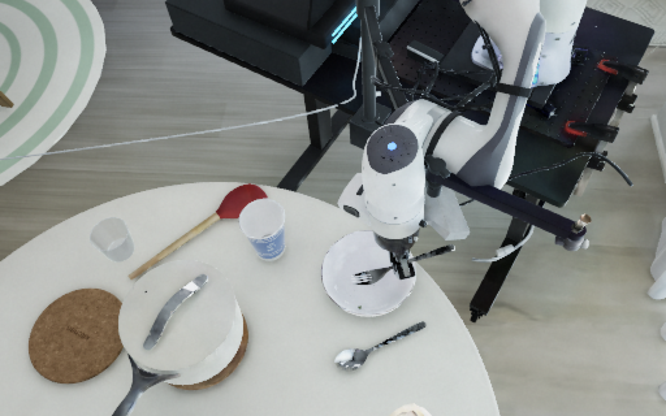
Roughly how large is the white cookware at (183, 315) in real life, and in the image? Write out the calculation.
Physical span ~ 20.1 cm
Endpoints: (119, 315), (235, 315)
Apparent span = 235 - 119 = 116 px
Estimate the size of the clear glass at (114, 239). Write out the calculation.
Physical span ~ 9.2 cm
Endpoints: (97, 223), (130, 255)
Apparent span = sqrt((130 - 97)**2 + (255 - 223)**2) = 46 px
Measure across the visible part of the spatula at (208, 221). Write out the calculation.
Physical span ~ 32.4 cm
Endpoints: (128, 276), (259, 187)
Apparent span = sqrt((259 - 128)**2 + (276 - 187)**2) = 158 px
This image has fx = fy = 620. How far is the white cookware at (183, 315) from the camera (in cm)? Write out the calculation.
Depth = focal length * physical span / apparent span = 620 * 20.1 / 116 = 107.4 cm
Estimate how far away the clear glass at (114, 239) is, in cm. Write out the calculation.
Depth = focal length * physical span / apparent span = 620 * 9.2 / 46 = 124.0 cm
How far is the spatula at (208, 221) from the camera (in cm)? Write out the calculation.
Depth = focal length * physical span / apparent span = 620 * 32.4 / 158 = 127.1 cm
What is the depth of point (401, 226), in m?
0.900
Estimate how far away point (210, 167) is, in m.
2.342
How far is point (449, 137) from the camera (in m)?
0.843
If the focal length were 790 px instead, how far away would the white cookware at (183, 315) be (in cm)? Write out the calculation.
Depth = focal length * physical span / apparent span = 790 * 20.1 / 116 = 136.9 cm
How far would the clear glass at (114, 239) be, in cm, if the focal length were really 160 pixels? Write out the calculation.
Depth = focal length * physical span / apparent span = 160 * 9.2 / 46 = 32.0 cm
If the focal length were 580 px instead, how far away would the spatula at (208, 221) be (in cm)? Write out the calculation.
Depth = focal length * physical span / apparent span = 580 * 32.4 / 158 = 118.9 cm
